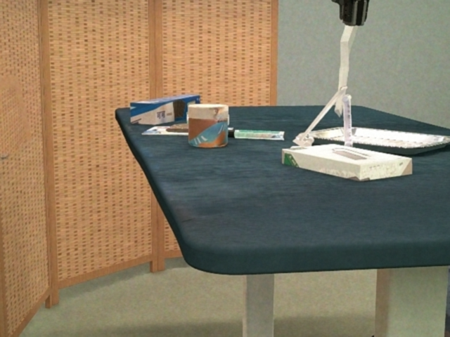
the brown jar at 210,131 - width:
5 centimetres.
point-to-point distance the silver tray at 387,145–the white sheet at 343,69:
36 centimetres.
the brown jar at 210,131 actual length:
7 centimetres.
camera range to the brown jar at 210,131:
127 centimetres.
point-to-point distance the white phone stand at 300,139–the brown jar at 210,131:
17 centimetres.
